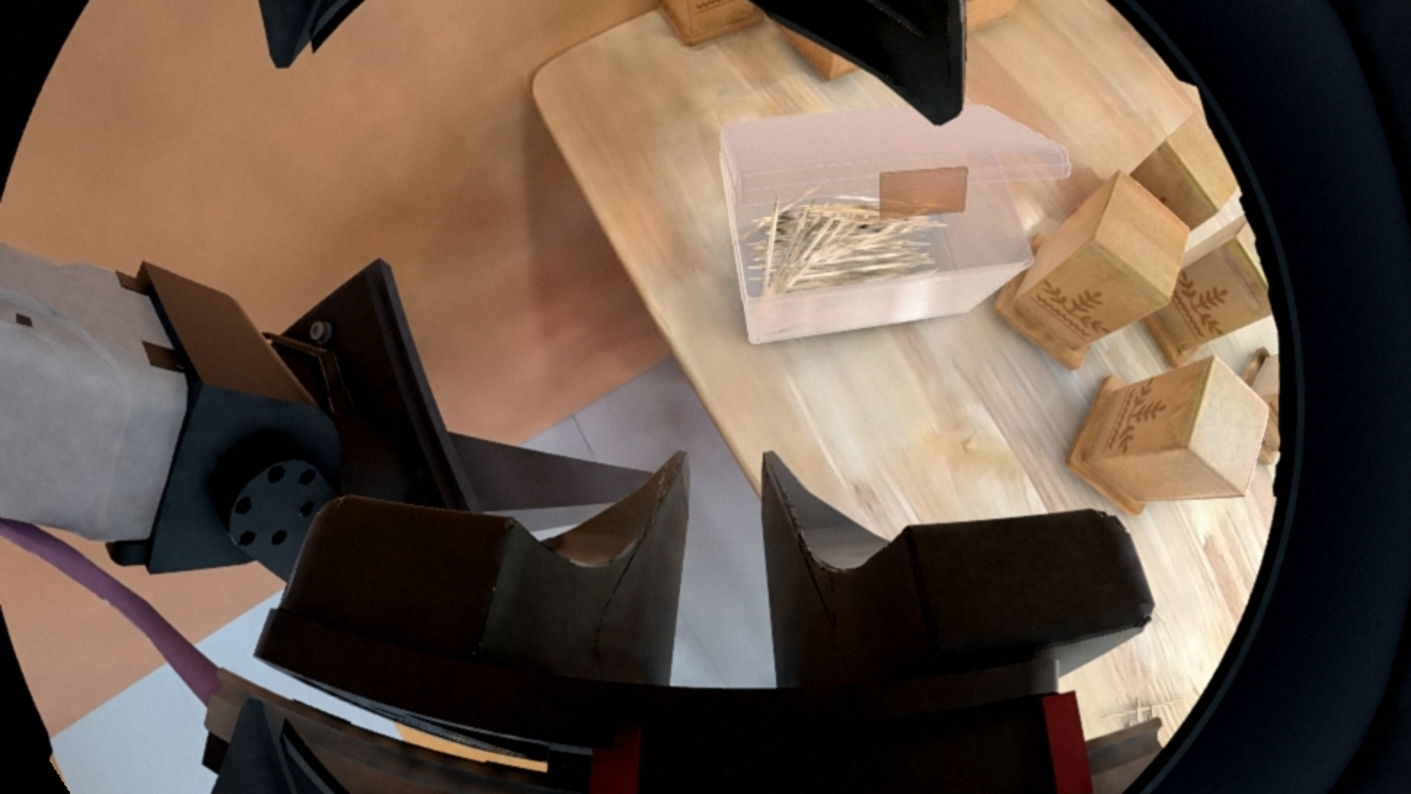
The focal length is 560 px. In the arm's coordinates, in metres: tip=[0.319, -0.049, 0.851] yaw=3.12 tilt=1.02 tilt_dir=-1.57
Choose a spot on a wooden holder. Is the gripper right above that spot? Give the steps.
Wooden holder: at (1046, 340)
Spot straight below the gripper: (748, 481)
Error right in the picture ≈ 0.152 m
Error up in the picture ≈ 0.056 m
Picture right, in the arm's axes = (cos(yaw), sin(yaw)) = (cos(3.12), sin(3.12)) = (-1.000, 0.022)
Picture up, in the arm's axes = (-sin(yaw), cos(yaw)) = (-0.022, -1.000)
Move = error right · picture right + error up · picture up = 0.152 · (-1.000, 0.022) + 0.056 · (-0.022, -1.000) = (-0.153, -0.053) m
Target = tip + move = (0.319, -0.049) + (-0.153, -0.053) = (0.166, -0.102) m
Distance to move = √((-0.153)² + (-0.053)²) = 0.162 m
Lined up (within 0.02 m)? 0.162 ≥ 0.02, so no
